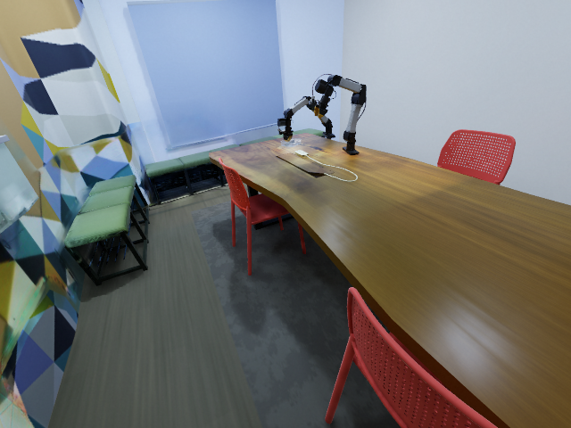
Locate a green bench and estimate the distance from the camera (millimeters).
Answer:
(101, 218), 1899 millimeters

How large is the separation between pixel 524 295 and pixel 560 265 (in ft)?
0.718

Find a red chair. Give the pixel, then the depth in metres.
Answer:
(495, 179), 1.750 metres

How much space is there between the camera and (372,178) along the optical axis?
1.504 m

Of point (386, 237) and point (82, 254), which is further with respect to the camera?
point (82, 254)

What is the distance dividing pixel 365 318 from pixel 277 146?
1943 millimetres

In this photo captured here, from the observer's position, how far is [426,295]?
74.6cm

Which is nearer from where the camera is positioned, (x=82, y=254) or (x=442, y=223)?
(x=442, y=223)

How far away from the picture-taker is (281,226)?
2.399 meters

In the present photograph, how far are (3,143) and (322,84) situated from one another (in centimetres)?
190.7

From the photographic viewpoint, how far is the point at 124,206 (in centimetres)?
208.0

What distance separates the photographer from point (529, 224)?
3.327 ft

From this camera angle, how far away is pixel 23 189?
1293 mm

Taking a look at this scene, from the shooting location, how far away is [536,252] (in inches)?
34.47

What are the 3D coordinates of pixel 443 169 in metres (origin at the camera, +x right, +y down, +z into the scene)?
(0.938, -0.264, 1.536)

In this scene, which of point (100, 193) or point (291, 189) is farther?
point (100, 193)

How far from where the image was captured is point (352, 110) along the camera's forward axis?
1.834 meters

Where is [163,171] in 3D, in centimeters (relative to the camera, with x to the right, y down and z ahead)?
(-155.8, -54.2, 300.8)
